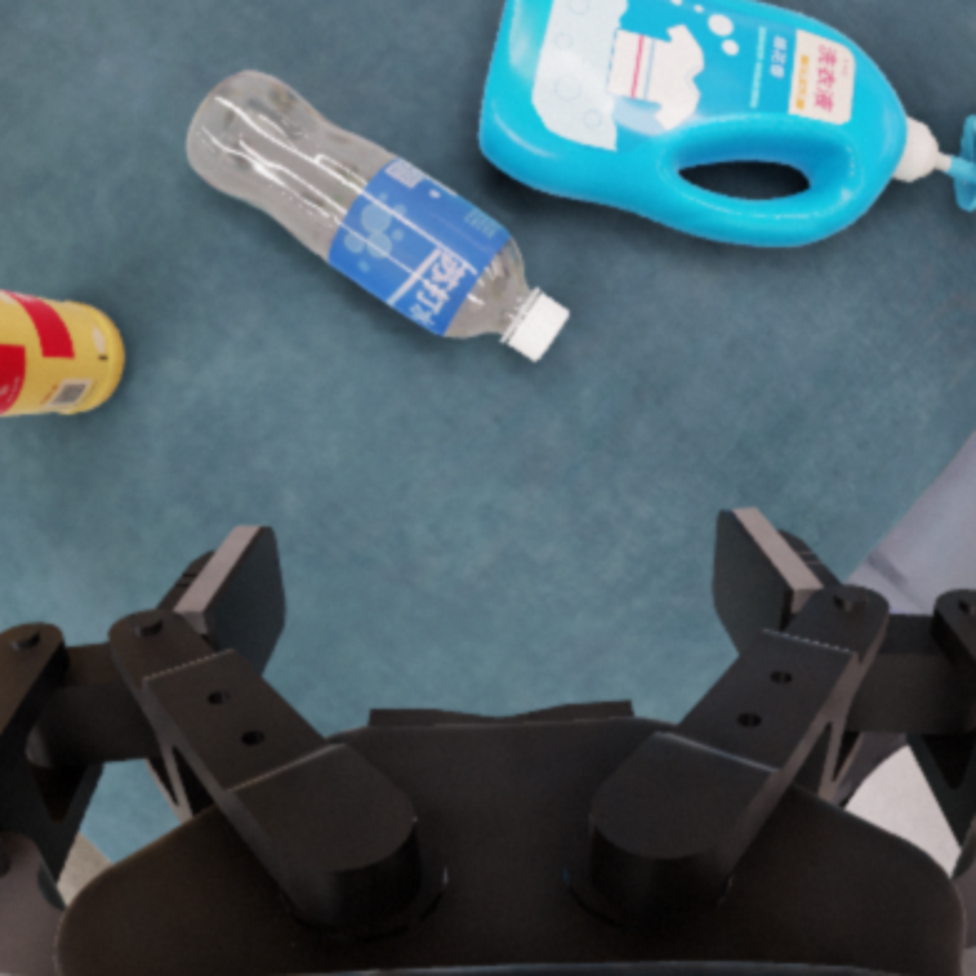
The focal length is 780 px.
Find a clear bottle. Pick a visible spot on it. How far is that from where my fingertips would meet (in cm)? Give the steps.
Where the fingertips would meet: at (496, 554), depth ≈ 15.3 cm
Clear bottle: at (255, 161), depth ≈ 34.9 cm
Forward = object depth - fingertip depth = 34.9 - 15.3 = 19.6 cm
Right of the fingertips ≈ -11.9 cm
Down from the fingertips ≈ -14.1 cm
Distance = √(forward² + right² + down²) = √(19.6² + (-11.9)² + (-14.1)²) = 26.9 cm
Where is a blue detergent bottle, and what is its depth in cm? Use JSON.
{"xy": [712, 66], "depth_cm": 35.3}
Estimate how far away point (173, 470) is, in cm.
40.8
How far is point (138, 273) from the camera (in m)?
0.406
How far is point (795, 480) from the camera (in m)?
0.422
